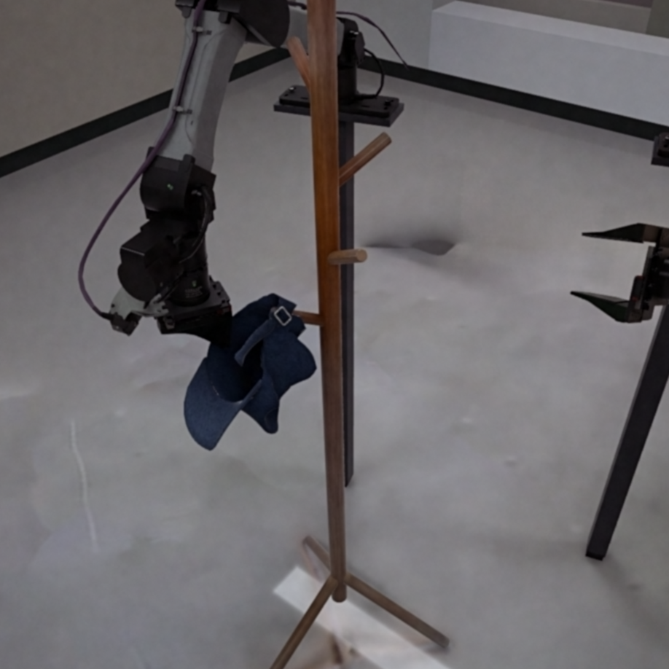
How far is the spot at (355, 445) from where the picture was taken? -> 1.99 meters
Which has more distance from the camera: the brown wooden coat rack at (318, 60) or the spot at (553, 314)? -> the spot at (553, 314)
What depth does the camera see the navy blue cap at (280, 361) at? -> 1.02 meters
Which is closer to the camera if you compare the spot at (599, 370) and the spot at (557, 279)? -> the spot at (599, 370)
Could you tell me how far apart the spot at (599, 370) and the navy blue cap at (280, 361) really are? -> 1.47 meters
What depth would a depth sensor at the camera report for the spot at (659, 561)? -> 1.69 meters
